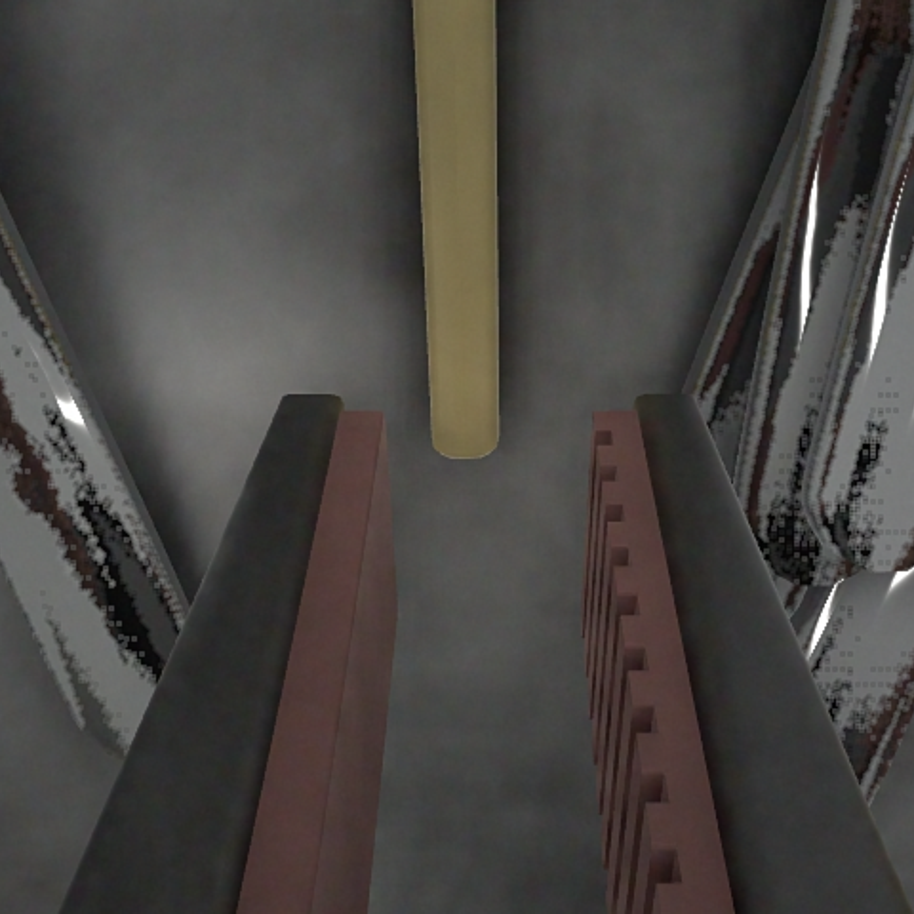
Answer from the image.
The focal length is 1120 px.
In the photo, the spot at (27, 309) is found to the left of the gripper.
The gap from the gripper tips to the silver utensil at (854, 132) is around 3.8 cm.
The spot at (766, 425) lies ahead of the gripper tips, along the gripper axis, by 1.5 cm.
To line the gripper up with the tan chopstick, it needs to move 0.3 cm to the left.
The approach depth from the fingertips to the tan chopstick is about 1.9 cm.
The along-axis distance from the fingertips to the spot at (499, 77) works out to 2.8 cm.
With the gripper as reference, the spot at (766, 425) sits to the right.
